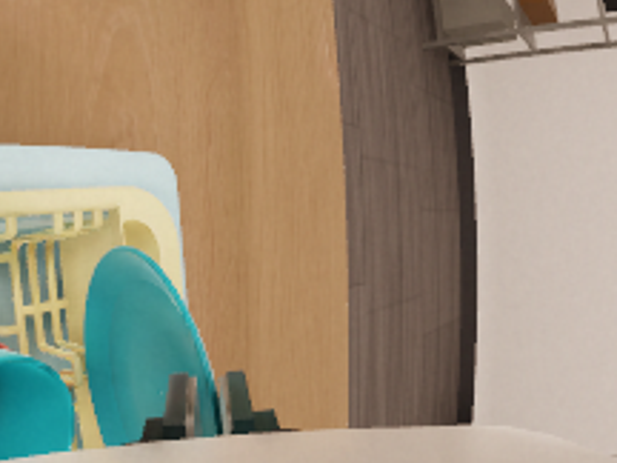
Question: Straight-line distance, the point at (x=181, y=444) to the yellow dish rack at pixel (x=149, y=227)? In inches, please. Just the number.
Answer: 6.3

Question: Out of the yellow dish rack at pixel (x=149, y=227) and the point at (x=207, y=204), which one is the farther away?
Answer: point at (x=207, y=204)

Question: I need to know if the point at (x=118, y=95) is closer than 6 inches to the camera.
Answer: No.

